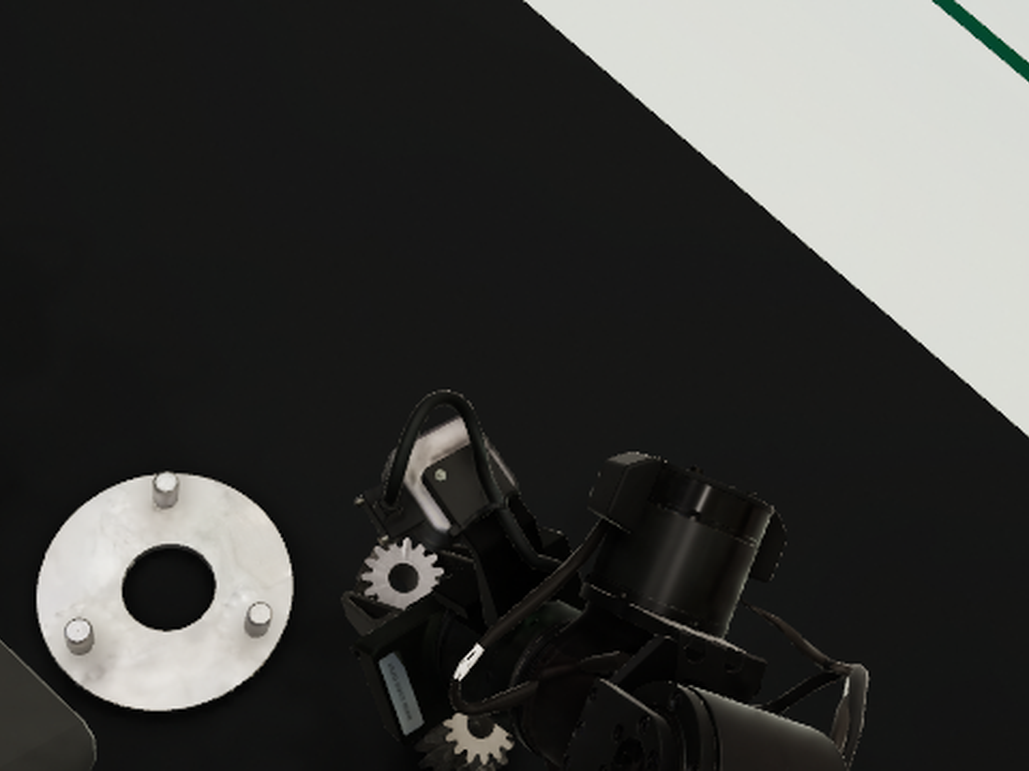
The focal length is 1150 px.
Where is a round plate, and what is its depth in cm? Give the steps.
Position in the image: (116, 515)
Opposite edges: (75, 683), (255, 503)
Size in the image = √((255 − 75)² + (683 − 503)²) = 255 px
Physical size ≈ 13.6 cm
Depth = focal length × physical size ÷ size in the image = 1150 × 13.6 ÷ 255 = 61.3 cm
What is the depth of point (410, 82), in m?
0.865
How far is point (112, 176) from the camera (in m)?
0.755
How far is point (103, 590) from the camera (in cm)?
63.3
